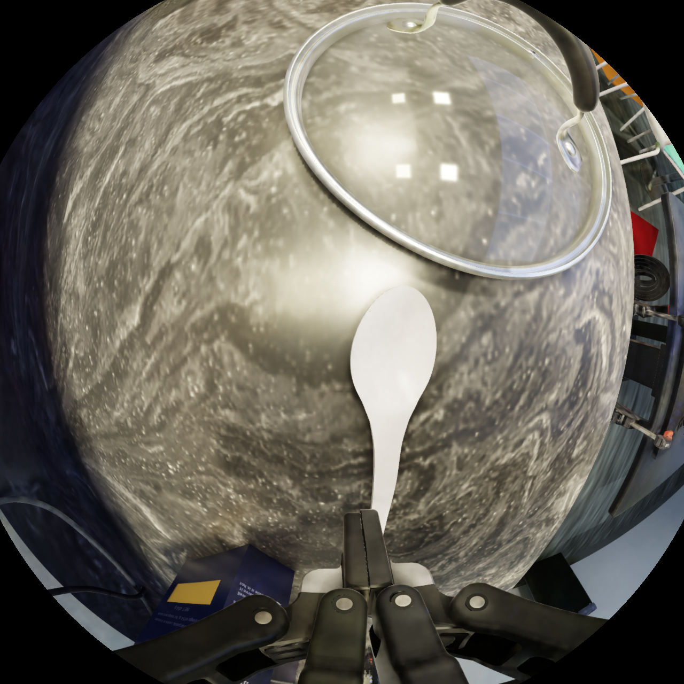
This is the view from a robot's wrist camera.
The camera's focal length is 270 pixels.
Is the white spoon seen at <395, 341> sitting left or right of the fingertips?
right
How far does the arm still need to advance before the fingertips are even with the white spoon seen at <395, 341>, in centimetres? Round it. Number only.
2
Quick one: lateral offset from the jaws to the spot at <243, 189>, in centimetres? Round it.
5 left
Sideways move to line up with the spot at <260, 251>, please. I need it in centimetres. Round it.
4 left
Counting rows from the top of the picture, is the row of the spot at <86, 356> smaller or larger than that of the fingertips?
smaller
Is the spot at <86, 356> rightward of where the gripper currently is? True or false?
false
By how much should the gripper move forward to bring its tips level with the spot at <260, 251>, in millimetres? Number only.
20
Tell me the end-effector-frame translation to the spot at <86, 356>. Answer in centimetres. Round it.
18 left, 6 up, 3 forward
